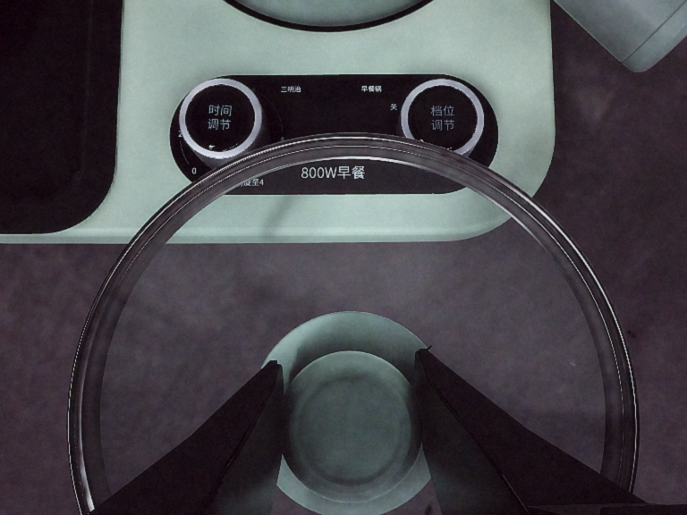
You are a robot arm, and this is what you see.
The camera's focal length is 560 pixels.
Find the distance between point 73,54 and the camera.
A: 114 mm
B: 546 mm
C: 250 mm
C

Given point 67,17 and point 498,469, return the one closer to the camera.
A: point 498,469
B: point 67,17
A

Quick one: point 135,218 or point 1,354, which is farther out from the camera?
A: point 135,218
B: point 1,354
B

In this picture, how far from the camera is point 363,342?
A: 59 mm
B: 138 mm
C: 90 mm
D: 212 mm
B

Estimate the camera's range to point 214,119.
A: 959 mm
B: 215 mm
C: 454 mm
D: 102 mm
B

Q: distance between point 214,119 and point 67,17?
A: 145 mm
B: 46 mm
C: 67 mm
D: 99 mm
D

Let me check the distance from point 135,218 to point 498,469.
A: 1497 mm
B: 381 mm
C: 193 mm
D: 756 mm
C

